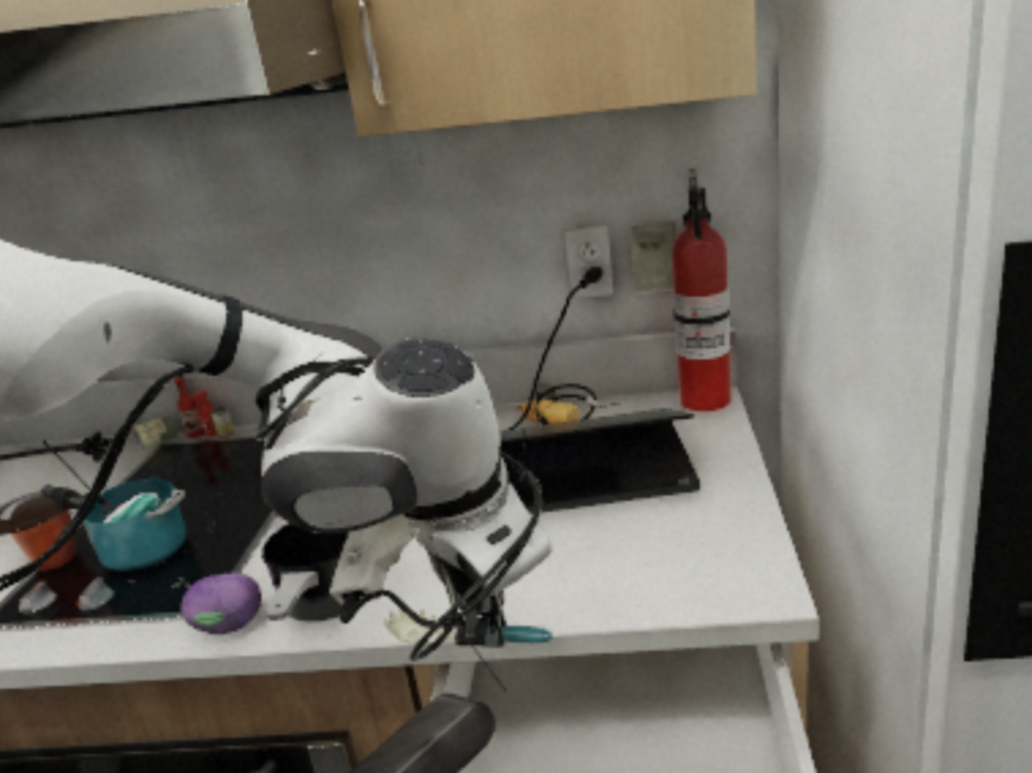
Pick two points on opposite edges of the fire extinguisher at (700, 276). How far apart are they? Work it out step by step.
True span ≈ 35.0 cm
Endpoints: (698, 185), (704, 410)
Span in the image = √((704 - 698)² + (410 - 185)²) = 225 px
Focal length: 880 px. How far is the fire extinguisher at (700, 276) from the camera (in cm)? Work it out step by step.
Depth = focal length · true span / span in the image = 880 · 35.0 / 225 = 136.9 cm
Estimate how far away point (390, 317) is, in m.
1.456
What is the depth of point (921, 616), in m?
0.805
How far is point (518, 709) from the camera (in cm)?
107.0
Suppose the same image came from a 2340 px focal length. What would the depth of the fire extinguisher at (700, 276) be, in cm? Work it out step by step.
Depth = focal length · true span / span in the image = 2340 · 35.0 / 225 = 364.0 cm
